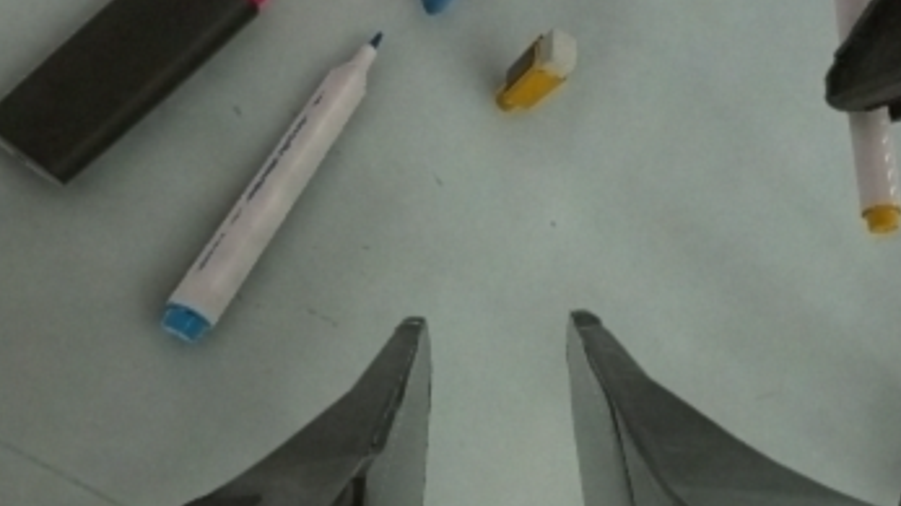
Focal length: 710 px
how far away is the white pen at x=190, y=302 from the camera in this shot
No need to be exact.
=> about 18 cm
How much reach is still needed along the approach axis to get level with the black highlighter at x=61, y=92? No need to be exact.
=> about 6 cm
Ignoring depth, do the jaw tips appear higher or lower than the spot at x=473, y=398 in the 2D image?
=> higher
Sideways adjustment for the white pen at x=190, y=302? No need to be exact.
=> left by 8 cm
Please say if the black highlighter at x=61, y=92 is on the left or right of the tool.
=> left
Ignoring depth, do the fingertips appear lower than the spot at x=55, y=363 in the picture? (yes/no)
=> no
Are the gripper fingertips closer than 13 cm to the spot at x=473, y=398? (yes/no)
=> yes
